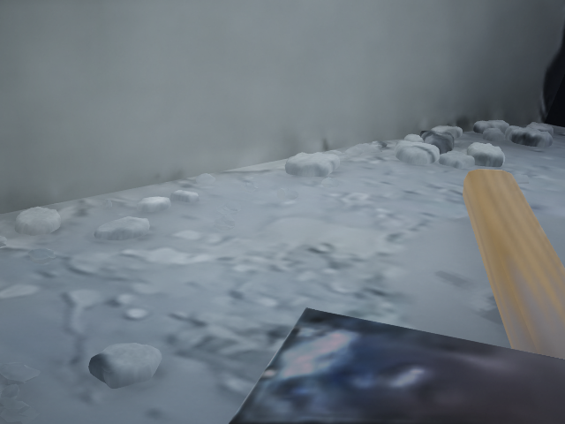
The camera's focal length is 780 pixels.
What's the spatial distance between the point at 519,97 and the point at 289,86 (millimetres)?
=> Estimated: 279 mm.
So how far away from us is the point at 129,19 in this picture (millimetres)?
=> Roughly 471 mm.
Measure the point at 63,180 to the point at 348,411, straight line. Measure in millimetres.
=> Roughly 303 mm in a straight line.
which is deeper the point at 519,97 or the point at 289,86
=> I think the point at 519,97.
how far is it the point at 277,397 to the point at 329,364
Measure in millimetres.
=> Roughly 23 mm.
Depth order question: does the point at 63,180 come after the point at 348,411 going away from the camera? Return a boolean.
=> True
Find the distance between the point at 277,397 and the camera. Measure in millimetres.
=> Around 232 mm.
